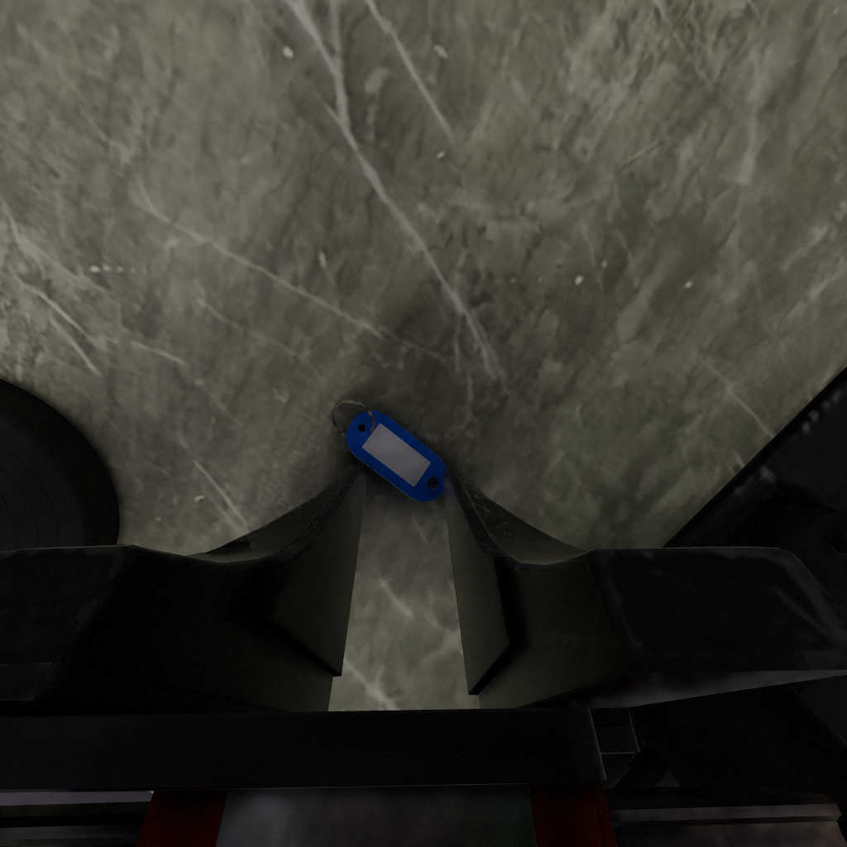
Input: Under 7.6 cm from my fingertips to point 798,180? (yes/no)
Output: no
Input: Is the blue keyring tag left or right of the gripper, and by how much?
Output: left 0.2 cm
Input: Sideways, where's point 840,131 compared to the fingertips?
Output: right 16.1 cm
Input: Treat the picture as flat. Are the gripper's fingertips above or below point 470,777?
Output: above
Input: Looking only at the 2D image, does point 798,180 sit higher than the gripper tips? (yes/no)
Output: yes
